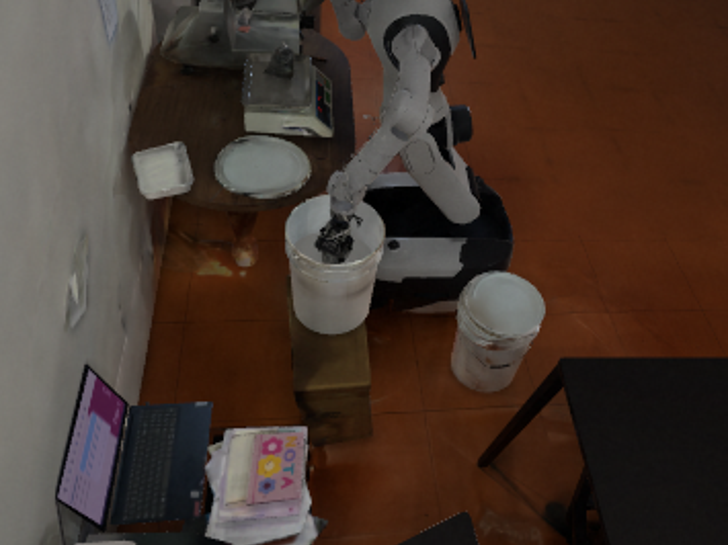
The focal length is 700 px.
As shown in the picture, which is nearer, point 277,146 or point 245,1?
point 277,146

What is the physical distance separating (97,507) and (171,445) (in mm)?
246

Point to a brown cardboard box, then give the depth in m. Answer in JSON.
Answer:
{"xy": [331, 416], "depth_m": 2.401}

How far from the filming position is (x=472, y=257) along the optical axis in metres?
2.786

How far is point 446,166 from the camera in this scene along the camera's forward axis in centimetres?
258.0

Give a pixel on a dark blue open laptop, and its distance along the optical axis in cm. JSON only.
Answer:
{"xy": [144, 488], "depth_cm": 198.2}

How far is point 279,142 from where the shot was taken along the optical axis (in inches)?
97.07

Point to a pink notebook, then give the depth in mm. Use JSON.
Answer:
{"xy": [273, 457], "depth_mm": 2003}

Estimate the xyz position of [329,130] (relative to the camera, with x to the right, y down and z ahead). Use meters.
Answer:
(-0.121, -0.504, 2.480)

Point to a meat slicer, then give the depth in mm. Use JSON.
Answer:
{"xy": [218, 33], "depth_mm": 2609}

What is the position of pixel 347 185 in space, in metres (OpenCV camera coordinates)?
(-0.046, -0.253, 2.034)

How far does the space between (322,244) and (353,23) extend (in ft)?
3.186

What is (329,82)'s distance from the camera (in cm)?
269.0

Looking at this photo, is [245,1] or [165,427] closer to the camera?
[165,427]

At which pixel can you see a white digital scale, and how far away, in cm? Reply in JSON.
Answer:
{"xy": [263, 121], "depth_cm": 245.1}

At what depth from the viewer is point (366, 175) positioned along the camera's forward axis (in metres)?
1.994

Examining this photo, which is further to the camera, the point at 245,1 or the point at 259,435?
the point at 245,1

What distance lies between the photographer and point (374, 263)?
2.181m

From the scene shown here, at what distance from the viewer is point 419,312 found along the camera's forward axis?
2.965 m

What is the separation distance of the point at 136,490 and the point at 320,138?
127.5 cm

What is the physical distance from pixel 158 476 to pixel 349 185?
96.1cm

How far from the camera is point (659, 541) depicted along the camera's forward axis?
1.630 metres
